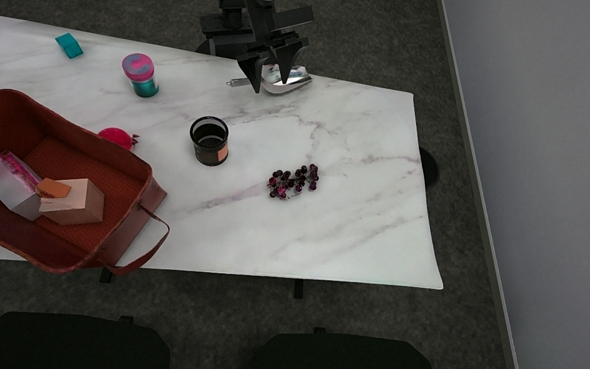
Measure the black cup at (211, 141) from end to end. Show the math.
Real size ≈ 12.9 cm
Edges: (204, 116), (218, 165)
Size in pixels = √((218 − 204)² + (165 − 116)²) = 51 px
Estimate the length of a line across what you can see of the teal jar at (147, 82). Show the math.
Real size ≈ 6.6 cm
Edges: (132, 87), (157, 80)
Size in pixels = √((157 − 132)² + (87 − 80)²) = 26 px
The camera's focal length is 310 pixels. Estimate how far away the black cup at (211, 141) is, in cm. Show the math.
Depth = focal length × real size / size in pixels = 310 × 12.9 / 51 = 78.4 cm
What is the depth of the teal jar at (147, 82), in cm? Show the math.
Depth = focal length × real size / size in pixels = 310 × 6.6 / 26 = 78.7 cm
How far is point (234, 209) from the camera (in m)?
0.784
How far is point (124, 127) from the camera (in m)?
0.822
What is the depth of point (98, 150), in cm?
68.7
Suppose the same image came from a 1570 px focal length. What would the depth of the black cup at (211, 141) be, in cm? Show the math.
Depth = focal length × real size / size in pixels = 1570 × 12.9 / 51 = 397.1 cm
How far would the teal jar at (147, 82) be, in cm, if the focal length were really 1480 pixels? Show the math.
Depth = focal length × real size / size in pixels = 1480 × 6.6 / 26 = 375.7 cm
